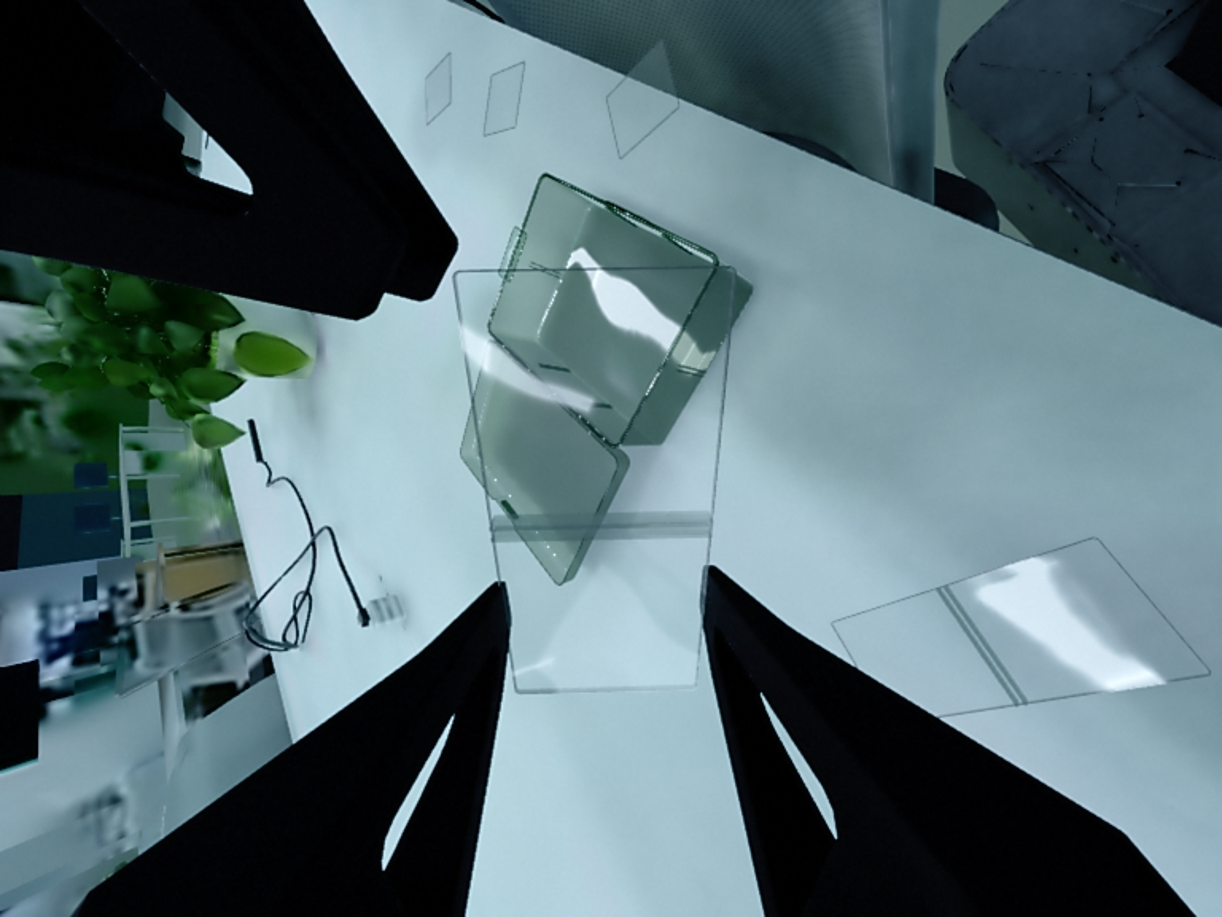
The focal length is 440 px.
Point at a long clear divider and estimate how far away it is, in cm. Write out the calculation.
Position in the image: (613, 481)
Edge pixels: (482, 482), (717, 479)
Size in pixels = sqrt((717 - 482)**2 + (482 - 479)**2) = 235 px
Physical size ~ 5.1 cm
Distance = focal length * physical size / size in pixels = 440 * 5.1 / 235 = 9.5 cm
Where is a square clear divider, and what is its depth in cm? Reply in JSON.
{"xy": [441, 96], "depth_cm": 45.4}
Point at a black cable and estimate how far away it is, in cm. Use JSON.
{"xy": [363, 624], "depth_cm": 51.9}
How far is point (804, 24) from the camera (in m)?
0.321
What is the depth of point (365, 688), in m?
0.639
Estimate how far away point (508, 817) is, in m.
0.416
